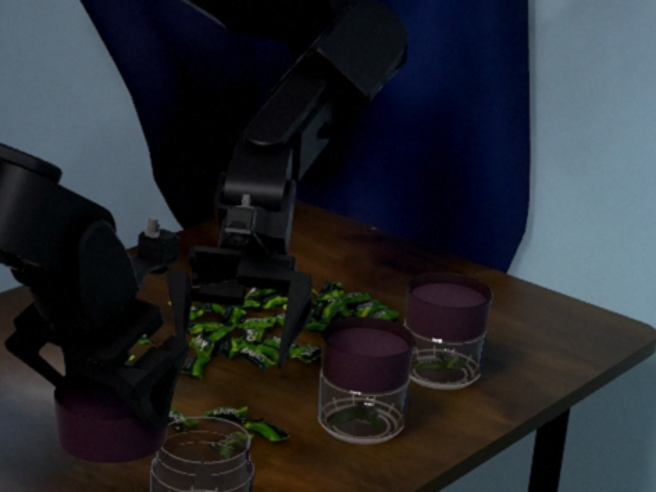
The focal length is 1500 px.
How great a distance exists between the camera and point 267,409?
1557mm

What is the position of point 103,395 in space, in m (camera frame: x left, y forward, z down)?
(0.184, 1.234, 0.122)

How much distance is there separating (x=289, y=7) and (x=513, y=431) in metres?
0.540

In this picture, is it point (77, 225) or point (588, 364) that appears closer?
point (77, 225)

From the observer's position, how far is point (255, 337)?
169.1 centimetres

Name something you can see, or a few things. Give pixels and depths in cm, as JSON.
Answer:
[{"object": "green candy", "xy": [264, 432], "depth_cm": 149.3}, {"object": "purple lid", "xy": [377, 356], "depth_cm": 148.7}, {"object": "clear jar", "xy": [370, 413], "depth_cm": 148.2}]

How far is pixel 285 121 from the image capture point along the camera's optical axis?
5.065ft

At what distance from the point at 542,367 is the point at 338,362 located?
1.058 ft

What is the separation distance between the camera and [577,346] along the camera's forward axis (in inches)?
68.98

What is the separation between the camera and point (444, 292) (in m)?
1.645

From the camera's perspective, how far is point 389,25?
171.6cm

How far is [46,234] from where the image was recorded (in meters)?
1.053

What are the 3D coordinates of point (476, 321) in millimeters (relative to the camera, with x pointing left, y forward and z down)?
(-157, 1597, 80)

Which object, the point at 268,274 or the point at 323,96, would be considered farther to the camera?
the point at 323,96

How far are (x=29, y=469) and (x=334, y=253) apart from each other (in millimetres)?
649

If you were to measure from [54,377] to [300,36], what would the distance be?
2.148ft

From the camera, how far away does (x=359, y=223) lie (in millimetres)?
2070

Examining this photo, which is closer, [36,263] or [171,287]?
[36,263]
